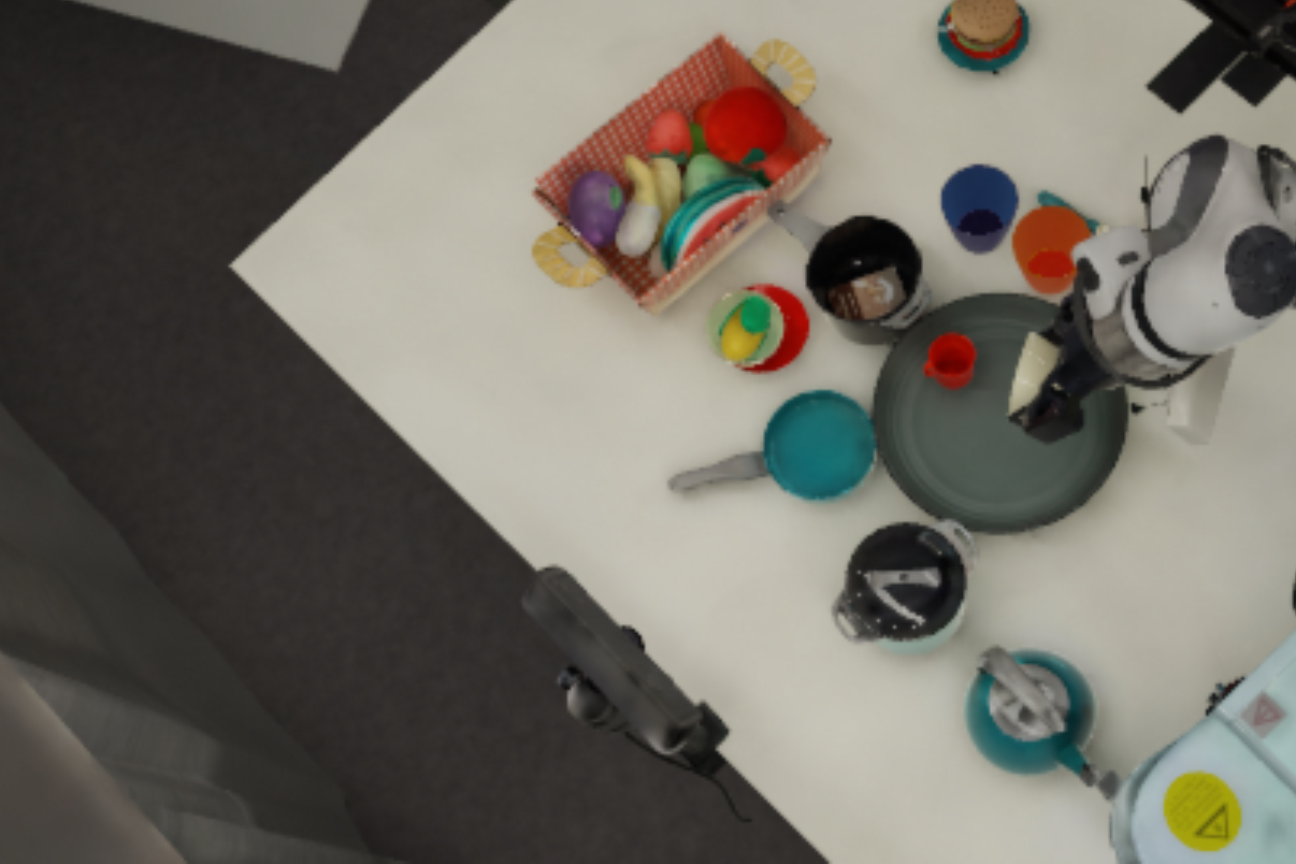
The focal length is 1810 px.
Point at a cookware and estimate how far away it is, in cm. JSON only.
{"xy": [901, 569], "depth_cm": 167.3}
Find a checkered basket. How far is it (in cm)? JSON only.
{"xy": [685, 95], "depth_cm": 189.3}
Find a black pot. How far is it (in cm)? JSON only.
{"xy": [872, 246], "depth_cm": 185.4}
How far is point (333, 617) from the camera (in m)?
2.64
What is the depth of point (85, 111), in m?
2.98
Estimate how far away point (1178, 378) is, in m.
1.47
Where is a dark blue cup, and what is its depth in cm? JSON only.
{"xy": [991, 191], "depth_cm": 184.4}
